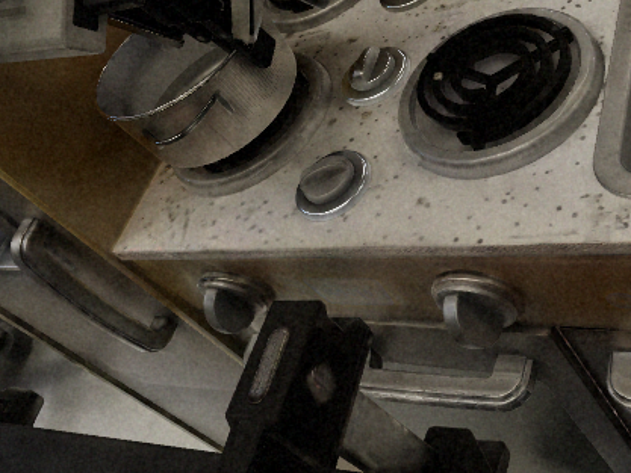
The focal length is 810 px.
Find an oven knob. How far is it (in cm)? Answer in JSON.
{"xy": [460, 307], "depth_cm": 46.0}
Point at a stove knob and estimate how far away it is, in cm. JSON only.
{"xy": [313, 179], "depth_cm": 50.6}
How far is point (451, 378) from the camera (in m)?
0.542
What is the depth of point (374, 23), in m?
0.620
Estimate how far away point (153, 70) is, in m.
0.588
